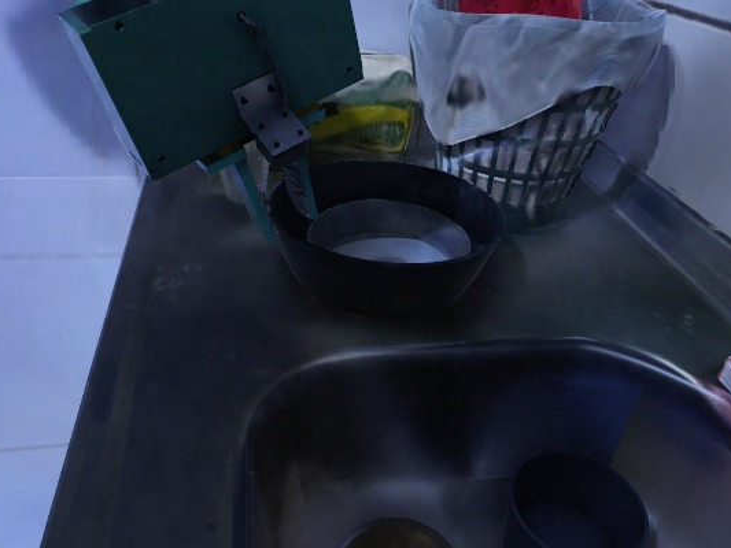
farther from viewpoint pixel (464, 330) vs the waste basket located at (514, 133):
The waste basket located at (514, 133)
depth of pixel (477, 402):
19.0 in
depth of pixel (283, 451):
16.9 in
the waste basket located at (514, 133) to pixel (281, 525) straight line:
15.1 in
